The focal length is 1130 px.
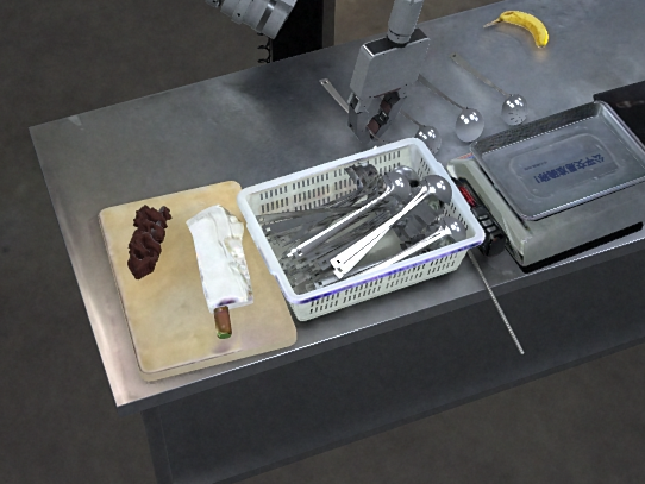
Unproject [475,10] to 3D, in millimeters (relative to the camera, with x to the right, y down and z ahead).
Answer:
(385, -584, 2878)

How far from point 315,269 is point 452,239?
0.28 metres

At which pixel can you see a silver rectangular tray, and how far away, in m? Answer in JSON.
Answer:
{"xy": [578, 145], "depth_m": 2.405}

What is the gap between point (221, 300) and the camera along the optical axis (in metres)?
2.22

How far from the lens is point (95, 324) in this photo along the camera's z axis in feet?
7.38

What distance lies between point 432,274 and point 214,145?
0.60 m

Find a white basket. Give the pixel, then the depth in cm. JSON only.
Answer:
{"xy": [250, 200], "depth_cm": 233.6}

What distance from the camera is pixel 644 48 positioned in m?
2.79

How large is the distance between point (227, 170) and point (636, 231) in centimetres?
89.1

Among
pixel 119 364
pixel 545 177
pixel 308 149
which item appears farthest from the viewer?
pixel 308 149

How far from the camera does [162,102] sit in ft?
8.70

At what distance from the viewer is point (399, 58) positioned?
7.663 feet

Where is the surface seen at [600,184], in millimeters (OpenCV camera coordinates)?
(569, -117, 2336)

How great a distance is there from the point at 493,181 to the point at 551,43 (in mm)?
649

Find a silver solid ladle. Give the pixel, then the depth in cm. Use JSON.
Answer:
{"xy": [474, 120], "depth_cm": 254.3}

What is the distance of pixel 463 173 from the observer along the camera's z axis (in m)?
2.44

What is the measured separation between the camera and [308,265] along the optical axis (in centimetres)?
231.9

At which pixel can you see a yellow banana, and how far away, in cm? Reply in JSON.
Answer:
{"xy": [534, 26], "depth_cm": 279.5}

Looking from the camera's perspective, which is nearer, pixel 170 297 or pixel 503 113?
pixel 170 297

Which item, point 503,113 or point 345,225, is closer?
point 345,225

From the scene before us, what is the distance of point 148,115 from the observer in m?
2.62
